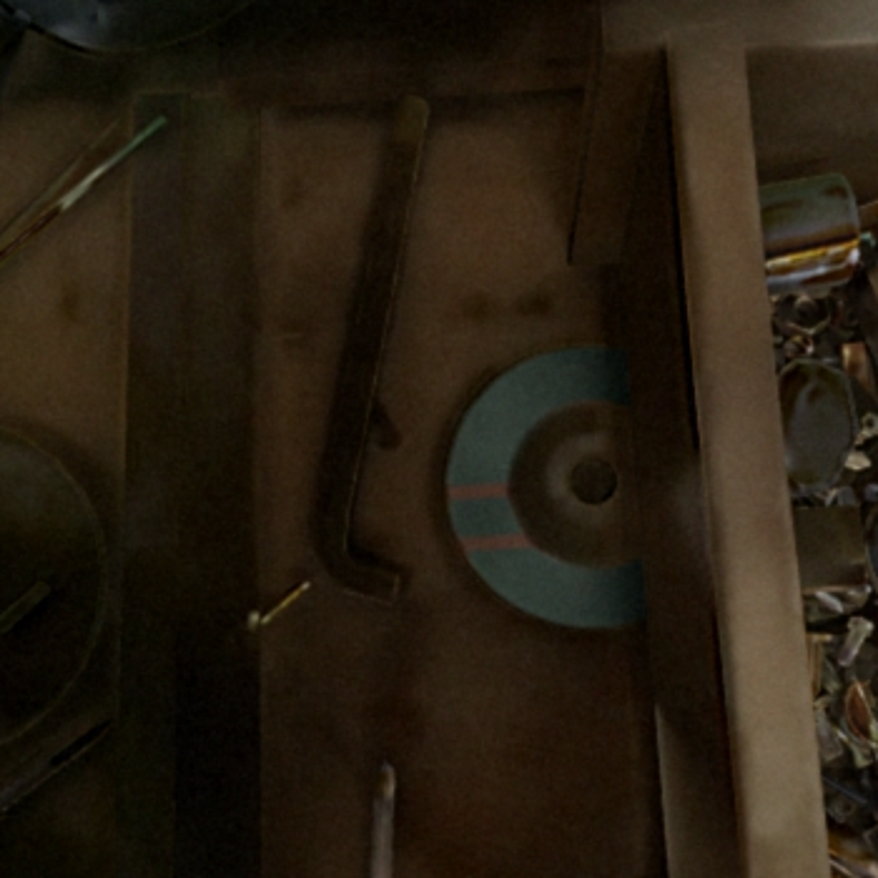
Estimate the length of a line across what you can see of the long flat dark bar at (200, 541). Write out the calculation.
Actual size ≈ 4.7 cm
Endpoints: (122, 541), (260, 541)
Apparent size = 260 - 122 = 138 px
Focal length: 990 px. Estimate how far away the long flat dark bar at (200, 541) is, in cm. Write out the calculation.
Depth = focal length × actual size / apparent size = 990 × 4.7 / 138 = 33.7 cm
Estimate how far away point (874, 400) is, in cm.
29.8
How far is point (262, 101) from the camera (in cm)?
35.2
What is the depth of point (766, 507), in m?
0.214
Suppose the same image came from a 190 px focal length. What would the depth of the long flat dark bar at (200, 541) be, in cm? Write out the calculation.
Depth = focal length × actual size / apparent size = 190 × 4.7 / 138 = 6.5 cm
